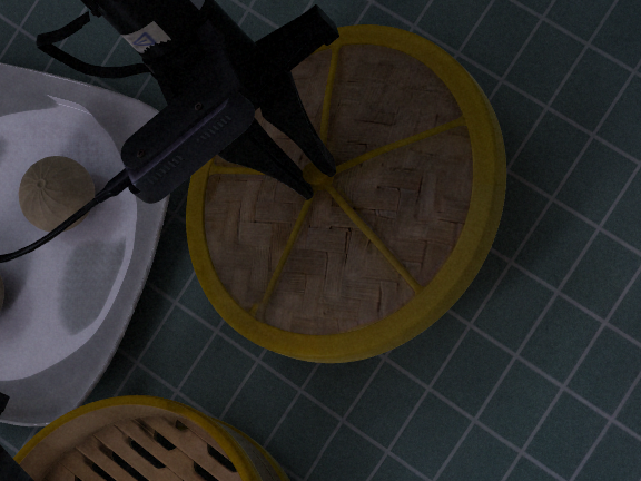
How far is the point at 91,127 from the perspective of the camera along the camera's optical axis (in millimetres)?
2255

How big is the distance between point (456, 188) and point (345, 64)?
0.404 ft

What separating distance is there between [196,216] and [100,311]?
0.119 meters

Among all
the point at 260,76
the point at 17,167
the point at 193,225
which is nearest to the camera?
the point at 260,76

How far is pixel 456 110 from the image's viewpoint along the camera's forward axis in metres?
2.064

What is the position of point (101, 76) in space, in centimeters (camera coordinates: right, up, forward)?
(-13.4, 10.1, 203.4)

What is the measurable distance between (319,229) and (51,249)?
250 millimetres

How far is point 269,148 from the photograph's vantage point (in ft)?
6.700

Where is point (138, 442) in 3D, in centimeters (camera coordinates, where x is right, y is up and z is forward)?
(-11.8, -13.1, 214.4)

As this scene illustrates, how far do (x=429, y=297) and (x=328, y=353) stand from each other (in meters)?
0.074

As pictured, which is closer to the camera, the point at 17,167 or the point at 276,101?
the point at 276,101

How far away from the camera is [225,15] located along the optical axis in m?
2.006

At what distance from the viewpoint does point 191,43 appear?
78.12 inches

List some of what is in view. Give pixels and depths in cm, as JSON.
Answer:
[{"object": "bamboo steamer", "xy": [102, 421], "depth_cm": 214.7}]

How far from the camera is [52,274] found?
88.02 inches

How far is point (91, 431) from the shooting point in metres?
2.157

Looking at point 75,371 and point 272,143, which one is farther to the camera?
point 75,371

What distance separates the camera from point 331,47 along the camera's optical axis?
212.2 centimetres
